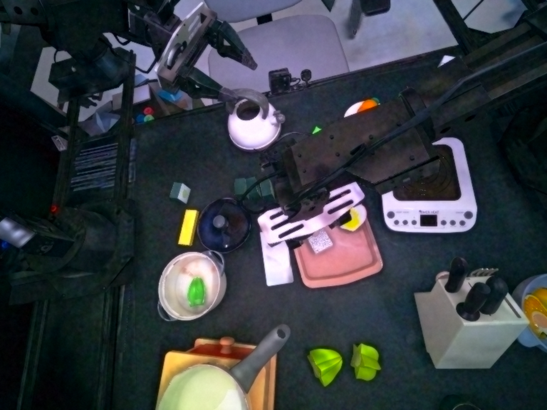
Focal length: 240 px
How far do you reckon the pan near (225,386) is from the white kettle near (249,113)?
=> Roughly 0.545m in a straight line.
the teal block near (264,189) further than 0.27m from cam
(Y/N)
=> Y
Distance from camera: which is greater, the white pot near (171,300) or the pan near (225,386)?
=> Probably the white pot.
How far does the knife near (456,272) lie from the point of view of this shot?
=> The knife near (456,272) sits about 0.290m away.
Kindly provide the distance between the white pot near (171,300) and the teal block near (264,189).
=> Around 0.274m, point to point.
